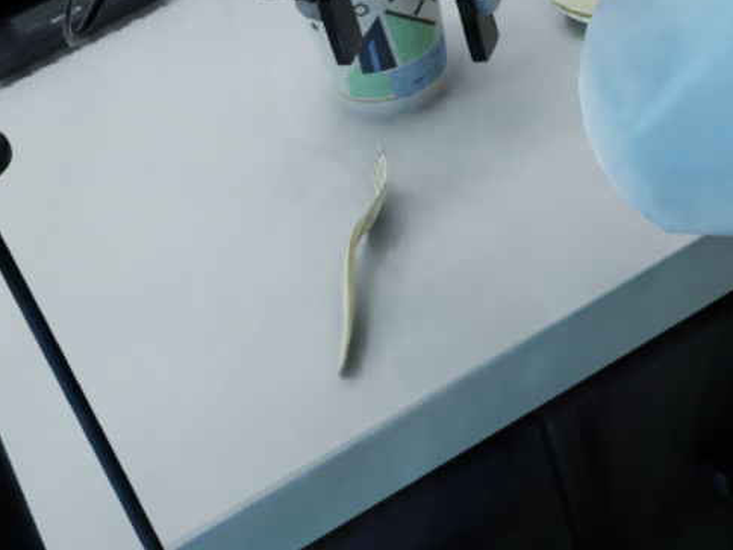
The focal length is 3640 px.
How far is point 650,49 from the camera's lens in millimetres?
1200

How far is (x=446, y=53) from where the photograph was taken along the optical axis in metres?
1.848

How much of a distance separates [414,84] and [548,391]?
0.212 m

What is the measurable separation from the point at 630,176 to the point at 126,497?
21.4 centimetres

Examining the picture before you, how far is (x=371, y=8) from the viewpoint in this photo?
1793 millimetres

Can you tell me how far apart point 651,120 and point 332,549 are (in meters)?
0.512

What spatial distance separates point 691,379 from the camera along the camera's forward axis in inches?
68.41

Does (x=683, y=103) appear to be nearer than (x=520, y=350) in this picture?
Yes

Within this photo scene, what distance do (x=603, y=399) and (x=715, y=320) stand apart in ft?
0.224

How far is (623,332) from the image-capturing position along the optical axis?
1.702 meters

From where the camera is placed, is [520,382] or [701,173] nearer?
[701,173]

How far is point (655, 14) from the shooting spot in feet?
3.937

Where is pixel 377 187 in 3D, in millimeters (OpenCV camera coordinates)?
(6, -43, 1786)

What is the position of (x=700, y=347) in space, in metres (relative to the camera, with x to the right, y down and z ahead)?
(0.159, 0.035, 1.731)

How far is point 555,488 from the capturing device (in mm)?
1724

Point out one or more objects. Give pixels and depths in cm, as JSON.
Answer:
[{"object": "cream fork", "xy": [362, 226], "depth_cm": 174.3}]

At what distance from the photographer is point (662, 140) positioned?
1.203 metres

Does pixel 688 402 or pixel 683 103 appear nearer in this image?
pixel 683 103
